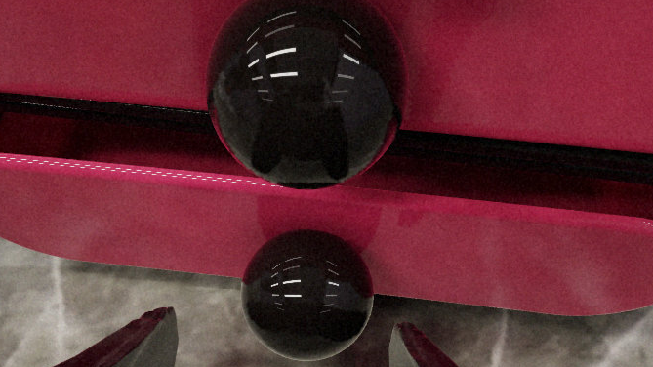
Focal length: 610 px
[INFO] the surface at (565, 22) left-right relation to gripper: Right.
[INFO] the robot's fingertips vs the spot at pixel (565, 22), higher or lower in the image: Lower.
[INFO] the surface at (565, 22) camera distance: 92 mm.
